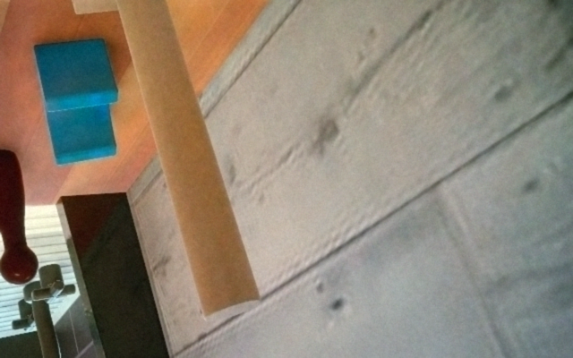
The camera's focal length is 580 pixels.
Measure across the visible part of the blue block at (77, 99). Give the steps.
Real size ≈ 3.0 cm
Edges: (44, 105), (118, 92)
Size in the image = √((118 − 44)² + (105 − 92)²) = 75 px
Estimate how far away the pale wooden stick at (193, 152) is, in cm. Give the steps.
Real size ≈ 1.5 cm
Edges: (161, 162), (213, 147)
Size in the image = √((213 − 161)² + (162 − 147)²) = 54 px
Distance = focal length × real size ÷ size in the image = 580 × 1.5 ÷ 54 = 16.1 cm
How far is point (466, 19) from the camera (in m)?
0.191
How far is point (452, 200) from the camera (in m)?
0.199
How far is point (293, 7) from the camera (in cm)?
26.0
